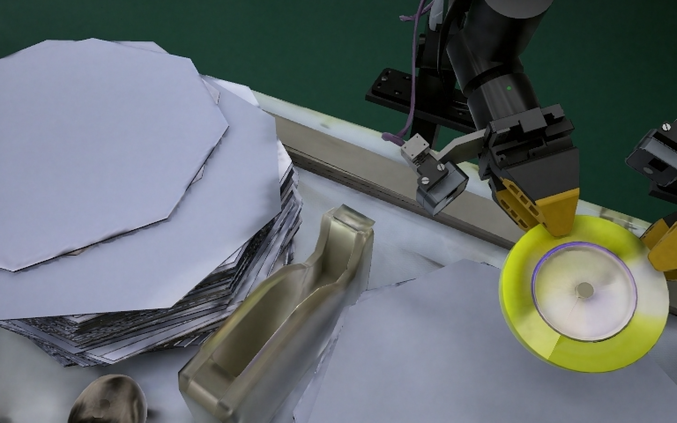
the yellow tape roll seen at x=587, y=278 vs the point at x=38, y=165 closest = The yellow tape roll seen at x=587, y=278
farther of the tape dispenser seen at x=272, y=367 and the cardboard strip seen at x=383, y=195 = The cardboard strip
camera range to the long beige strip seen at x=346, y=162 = 29.8 inches
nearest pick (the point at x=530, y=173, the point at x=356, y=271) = The point at x=530, y=173
